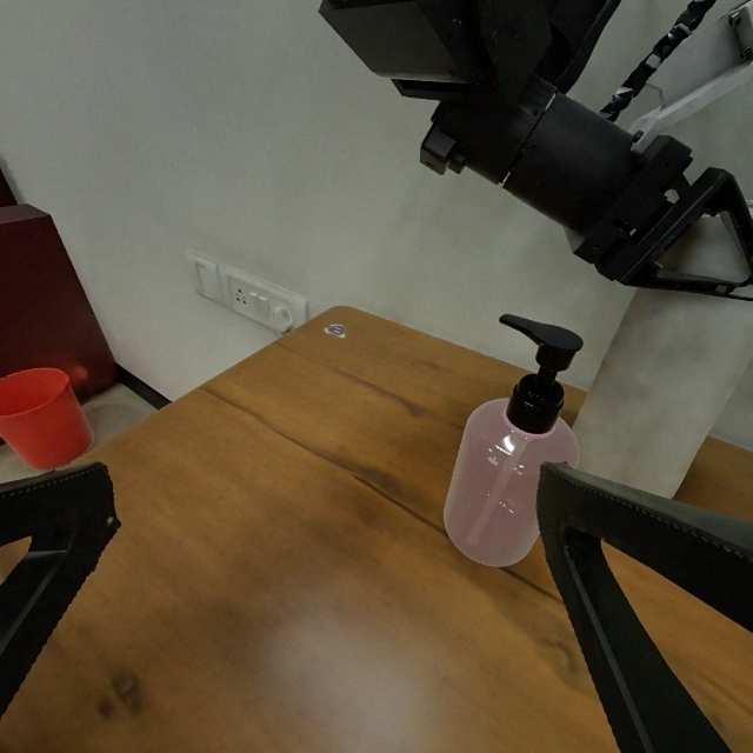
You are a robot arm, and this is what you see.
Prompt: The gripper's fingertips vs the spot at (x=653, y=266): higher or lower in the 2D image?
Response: Lower

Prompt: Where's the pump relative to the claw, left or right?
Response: Right

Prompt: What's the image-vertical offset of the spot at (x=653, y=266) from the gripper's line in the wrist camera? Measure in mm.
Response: Up 38 mm

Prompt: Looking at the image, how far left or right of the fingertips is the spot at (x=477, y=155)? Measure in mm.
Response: Right 71 mm

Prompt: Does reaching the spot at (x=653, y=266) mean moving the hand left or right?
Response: Right

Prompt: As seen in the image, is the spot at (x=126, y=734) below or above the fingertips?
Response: Below

